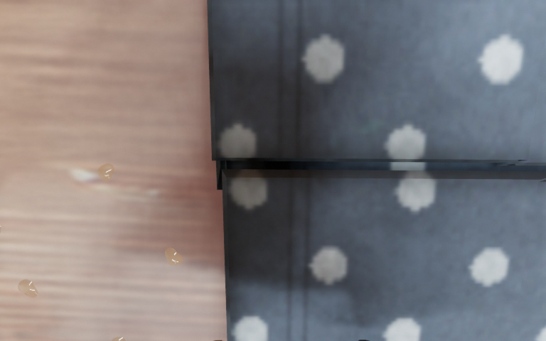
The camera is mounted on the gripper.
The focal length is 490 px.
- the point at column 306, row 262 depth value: 11.0 centimetres.
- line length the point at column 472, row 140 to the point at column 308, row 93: 3.6 centimetres.
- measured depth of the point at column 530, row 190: 10.4 centimetres.
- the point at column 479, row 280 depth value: 11.1 centimetres.
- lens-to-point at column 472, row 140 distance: 10.3 centimetres.
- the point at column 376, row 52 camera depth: 9.9 centimetres.
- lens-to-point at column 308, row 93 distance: 10.1 centimetres.
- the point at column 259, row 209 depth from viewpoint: 10.6 centimetres.
